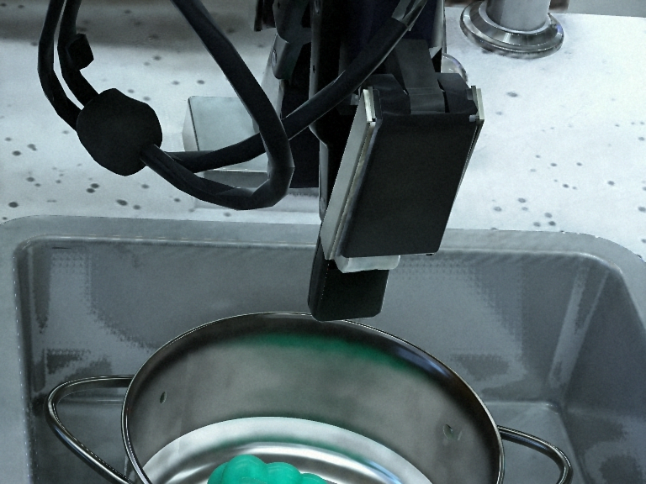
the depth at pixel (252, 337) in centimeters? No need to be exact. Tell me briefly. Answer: Its depth is about 76cm.
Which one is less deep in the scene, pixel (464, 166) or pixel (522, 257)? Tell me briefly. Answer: Pixel (464, 166) is nearer.
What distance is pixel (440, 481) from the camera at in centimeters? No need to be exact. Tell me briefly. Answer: 76cm or so.
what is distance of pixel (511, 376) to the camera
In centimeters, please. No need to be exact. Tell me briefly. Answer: Somewhere near 82cm.
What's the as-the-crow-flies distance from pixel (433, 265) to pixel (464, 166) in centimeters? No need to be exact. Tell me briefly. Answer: approx 25cm
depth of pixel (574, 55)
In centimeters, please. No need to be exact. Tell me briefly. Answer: Roughly 93cm.
